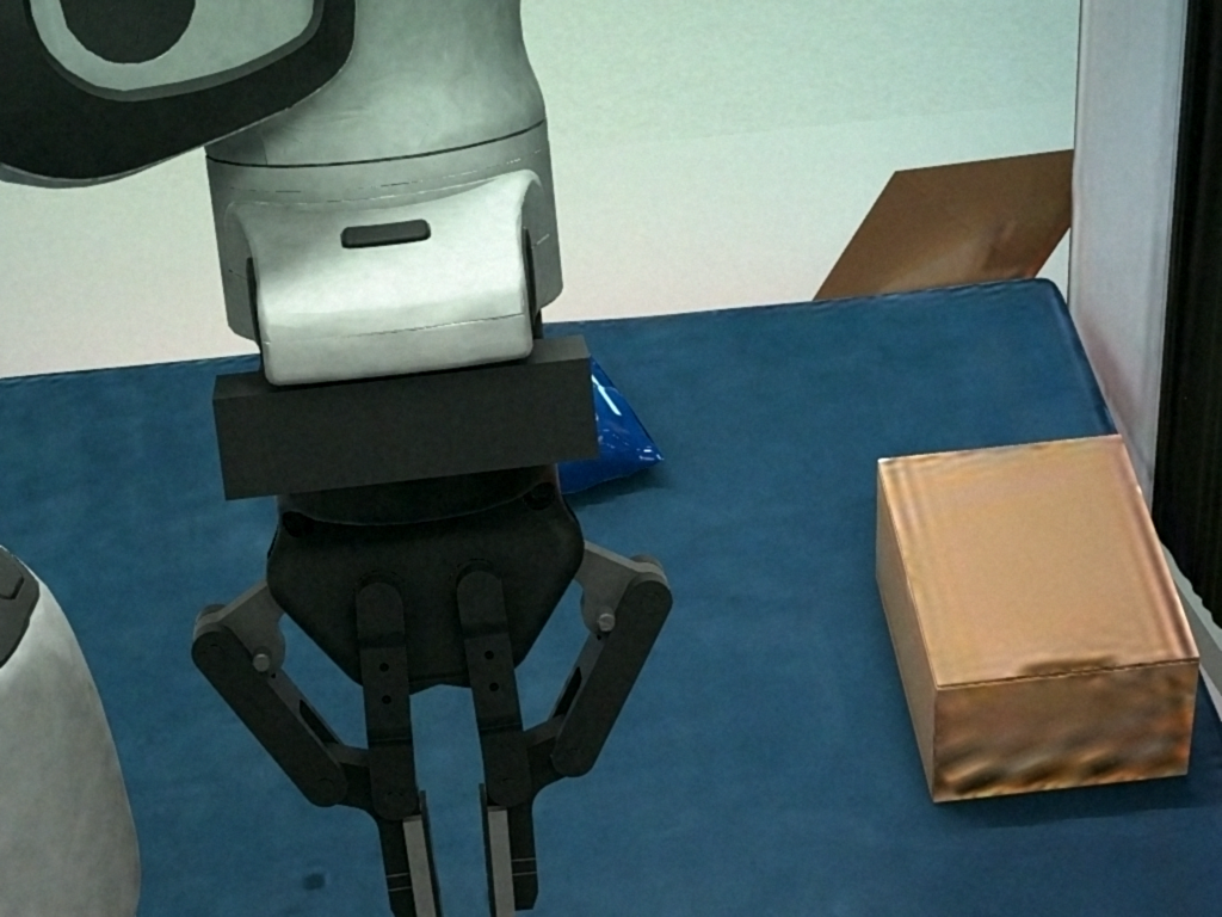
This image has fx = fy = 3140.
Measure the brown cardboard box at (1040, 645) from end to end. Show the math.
True size: about 12.5 cm
Opposite edges: (1018, 445), (1056, 789)
Size in the image = sqrt((1056 - 1018)^2 + (789 - 445)^2) = 346 px
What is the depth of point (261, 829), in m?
1.066
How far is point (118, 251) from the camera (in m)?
2.508
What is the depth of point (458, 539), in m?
0.825
